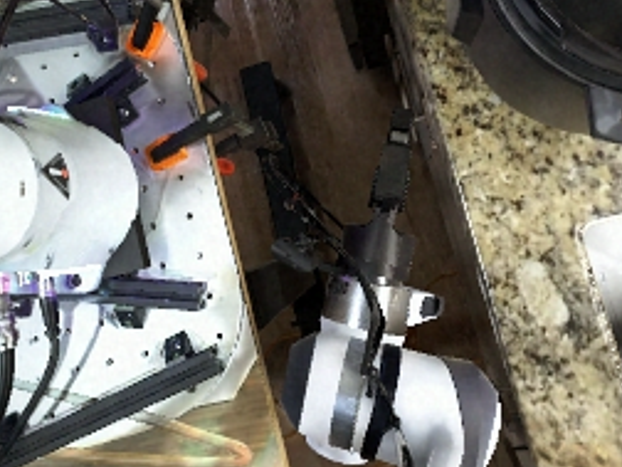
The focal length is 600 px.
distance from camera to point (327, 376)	51.8 centimetres.
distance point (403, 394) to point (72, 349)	33.2 centimetres.
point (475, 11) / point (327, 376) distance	31.0 centimetres.
